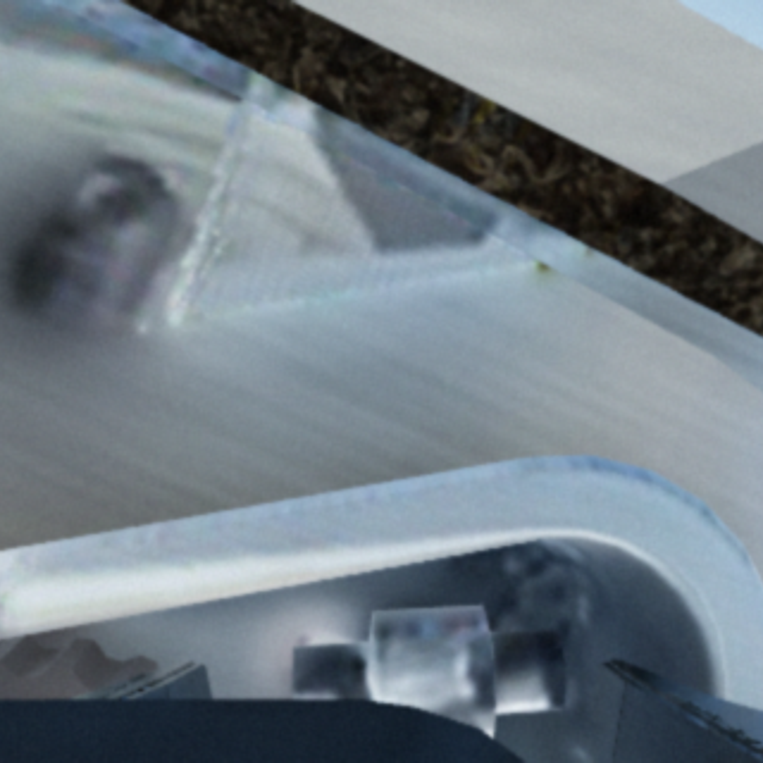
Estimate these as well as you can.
**Is pixel (561, 613) on the gripper's right or left side?**
Right

**How far does the hand have to reach forward to get level with pixel (561, 613)? In centimetres, please.**
2.8 cm

**does the gripper need to shift right to line up with pixel (339, 680)
(Y/N)**
N

**Are my finger tips less than 4 cm off from pixel (435, 633)? (Y/N)**
Y

**Compute the distance along the gripper's forward axis from the finger tips to pixel (339, 680). In centimetres, please.**
1.0 cm

